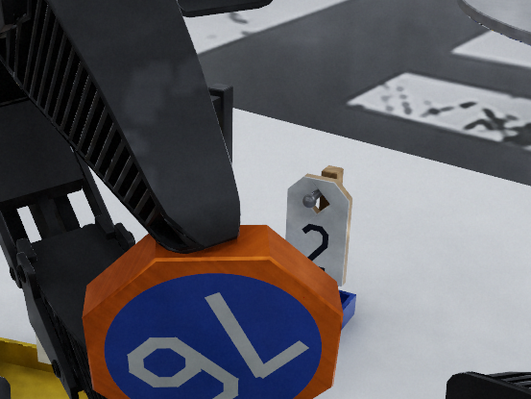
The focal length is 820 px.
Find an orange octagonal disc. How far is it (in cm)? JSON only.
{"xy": [247, 344], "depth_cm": 14.2}
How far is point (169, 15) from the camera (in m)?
0.13
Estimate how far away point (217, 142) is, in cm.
13.0
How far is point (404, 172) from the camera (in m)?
0.70
